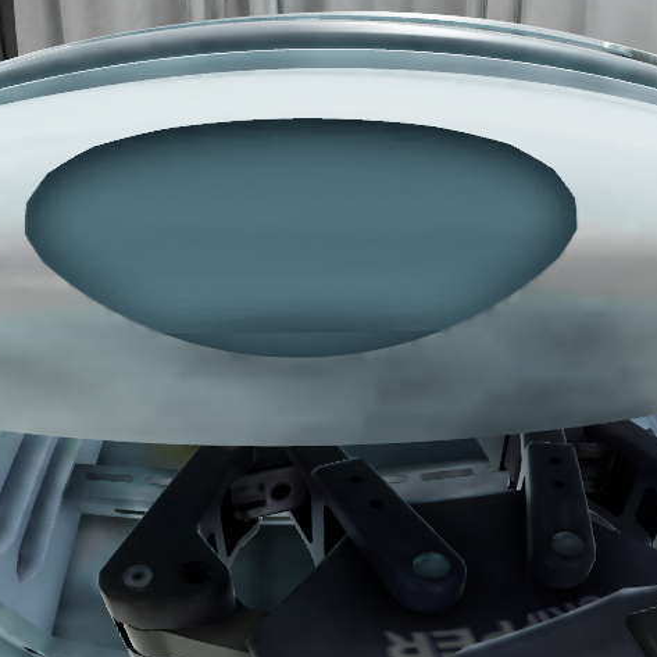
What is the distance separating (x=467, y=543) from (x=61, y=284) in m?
0.086

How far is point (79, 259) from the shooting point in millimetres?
34

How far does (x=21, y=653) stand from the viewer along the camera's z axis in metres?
0.108

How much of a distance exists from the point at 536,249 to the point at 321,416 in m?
0.026

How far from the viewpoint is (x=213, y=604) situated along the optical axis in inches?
2.67

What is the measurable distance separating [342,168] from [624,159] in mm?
20

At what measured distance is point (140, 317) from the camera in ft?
0.125

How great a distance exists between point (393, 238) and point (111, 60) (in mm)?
26

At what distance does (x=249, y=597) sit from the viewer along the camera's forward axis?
14.0 centimetres

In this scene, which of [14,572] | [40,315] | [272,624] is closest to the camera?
[40,315]

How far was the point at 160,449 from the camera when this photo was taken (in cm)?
18.8

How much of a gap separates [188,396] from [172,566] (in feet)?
0.227

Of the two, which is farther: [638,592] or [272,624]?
[272,624]

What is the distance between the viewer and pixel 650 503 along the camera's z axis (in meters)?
0.102

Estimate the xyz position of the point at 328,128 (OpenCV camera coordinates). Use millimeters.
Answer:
(0, -13, 30)

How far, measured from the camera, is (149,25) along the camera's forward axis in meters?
1.511

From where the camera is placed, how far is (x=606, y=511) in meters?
0.111

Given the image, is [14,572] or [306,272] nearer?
[306,272]

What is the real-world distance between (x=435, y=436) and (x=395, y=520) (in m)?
0.066

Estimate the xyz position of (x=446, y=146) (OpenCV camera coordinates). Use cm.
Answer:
(0.8, -1.3, 3.1)

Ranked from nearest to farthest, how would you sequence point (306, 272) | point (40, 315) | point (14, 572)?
1. point (40, 315)
2. point (306, 272)
3. point (14, 572)

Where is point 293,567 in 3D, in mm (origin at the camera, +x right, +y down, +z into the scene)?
(-11, 84, 150)
